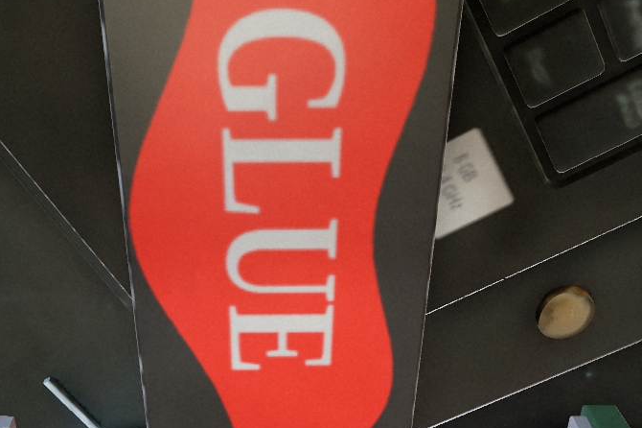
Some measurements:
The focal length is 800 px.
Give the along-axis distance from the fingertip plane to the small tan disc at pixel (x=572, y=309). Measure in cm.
6cm
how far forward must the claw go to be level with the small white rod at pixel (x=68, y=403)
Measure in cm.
9cm
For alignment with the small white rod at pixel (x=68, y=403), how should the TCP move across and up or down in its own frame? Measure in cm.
left 6cm and down 7cm
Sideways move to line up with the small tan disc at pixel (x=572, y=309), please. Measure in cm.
right 7cm
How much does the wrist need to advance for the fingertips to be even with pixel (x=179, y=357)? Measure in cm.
2cm
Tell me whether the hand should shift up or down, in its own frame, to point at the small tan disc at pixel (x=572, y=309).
down
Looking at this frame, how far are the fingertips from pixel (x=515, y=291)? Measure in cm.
9cm
